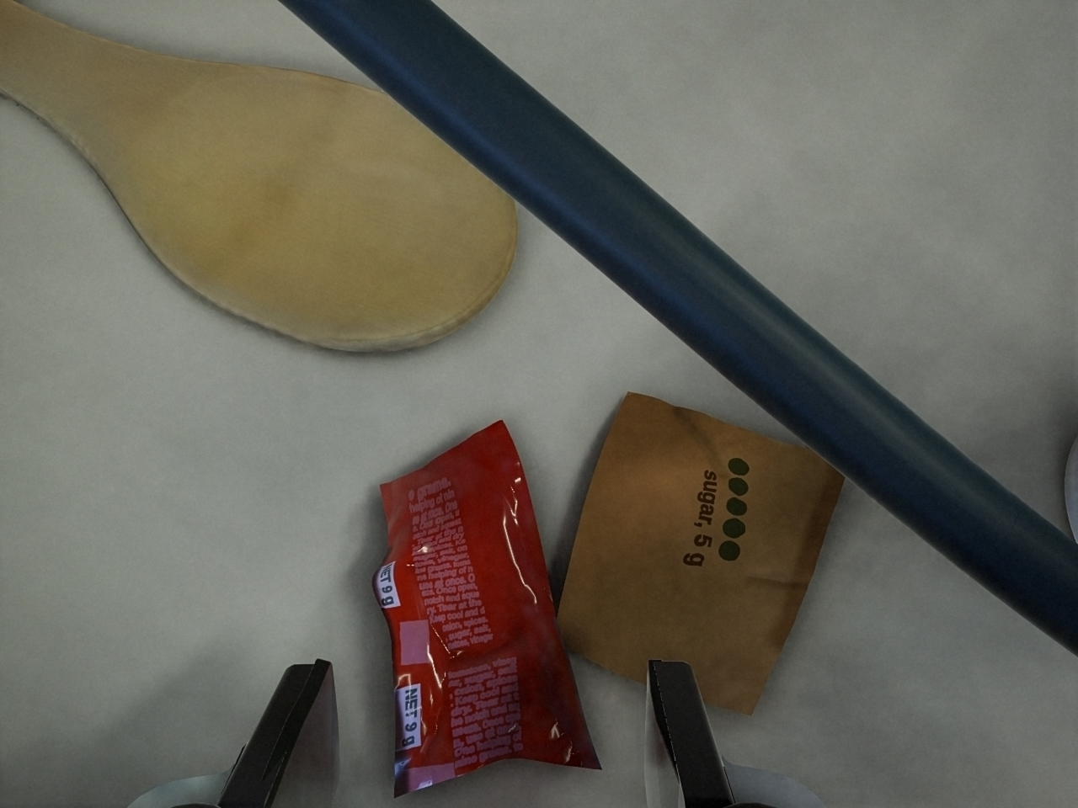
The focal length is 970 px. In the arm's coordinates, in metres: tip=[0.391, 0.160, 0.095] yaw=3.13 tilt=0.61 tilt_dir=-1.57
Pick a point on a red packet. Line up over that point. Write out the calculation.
Red packet: at (463, 657)
Going straight down, the gripper lands at: (494, 716)
Offset right in the picture ≈ -0.005 m
Offset up in the picture ≈ 0.010 m
Picture right, in the arm's axes = (cos(yaw), sin(yaw)) = (cos(3.13), sin(3.13)) = (-1.000, 0.012)
Picture up, in the arm's axes = (-sin(yaw), cos(yaw)) = (-0.012, -1.000)
Move = offset right × picture right + offset up × picture up = -0.005 × (-1.000, 0.012) + 0.010 × (-0.012, -1.000) = (0.005, -0.010) m
Goal = tip + move = (0.391, 0.160) + (0.005, -0.010) = (0.396, 0.150) m
Length of the move = √(0.005² + (-0.010)²) = 0.011 m
Lined up to begin with (within 0.02 m)? 0.011 < 0.02, so yes
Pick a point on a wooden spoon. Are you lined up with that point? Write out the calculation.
Wooden spoon: at (392, 247)
Going straight down, the gripper lands at: (494, 716)
Offset right in the picture ≈ -0.025 m
Offset up in the picture ≈ 0.101 m
Picture right, in the arm's axes = (cos(yaw), sin(yaw)) = (cos(3.13), sin(3.13)) = (-1.000, 0.012)
Picture up, in the arm's axes = (-sin(yaw), cos(yaw)) = (-0.012, -1.000)
Move = offset right × picture right + offset up × picture up = -0.025 × (-1.000, 0.012) + 0.101 × (-0.012, -1.000) = (0.024, -0.101) m
Goal = tip + move = (0.391, 0.160) + (0.024, -0.101) = (0.415, 0.059) m
Length of the move = √(0.024² + (-0.101)²) = 0.104 m
Lined up (within 0.02 m)? 0.104 ≥ 0.02, so no
